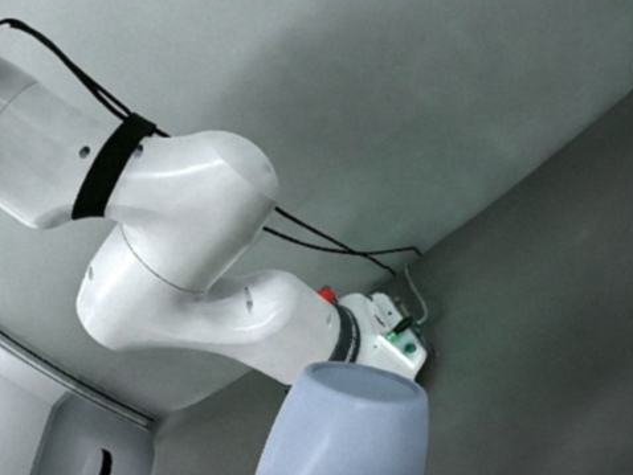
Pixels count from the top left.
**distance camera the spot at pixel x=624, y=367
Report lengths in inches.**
11.5

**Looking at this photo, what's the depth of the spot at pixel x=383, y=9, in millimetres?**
424

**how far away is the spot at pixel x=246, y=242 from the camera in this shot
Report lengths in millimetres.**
321

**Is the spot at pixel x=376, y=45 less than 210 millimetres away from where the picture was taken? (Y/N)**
N.

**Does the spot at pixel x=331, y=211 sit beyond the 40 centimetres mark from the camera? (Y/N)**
Y.

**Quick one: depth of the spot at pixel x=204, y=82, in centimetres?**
45.4

